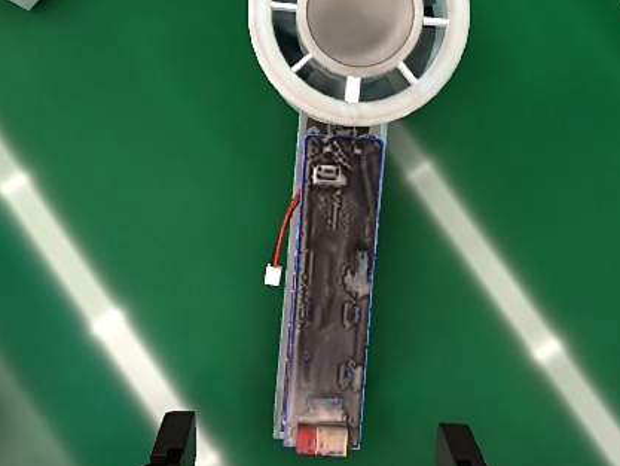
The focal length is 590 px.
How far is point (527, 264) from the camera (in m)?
0.214
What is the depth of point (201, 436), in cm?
20.4
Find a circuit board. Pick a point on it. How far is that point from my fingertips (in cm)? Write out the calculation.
Where the fingertips would meet: pixel (317, 437), depth ≈ 17.3 cm
Circuit board: pixel (335, 279), depth ≈ 17.2 cm
Forward = object depth - fingertip depth = 17.2 - 17.3 = -0.1 cm
Right of the fingertips ≈ 0.5 cm
Down from the fingertips ≈ -4.6 cm
Total distance = √(forward² + right² + down²) = √((-0.1)² + 0.5² + (-4.6)²) = 4.6 cm
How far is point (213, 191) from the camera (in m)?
0.211
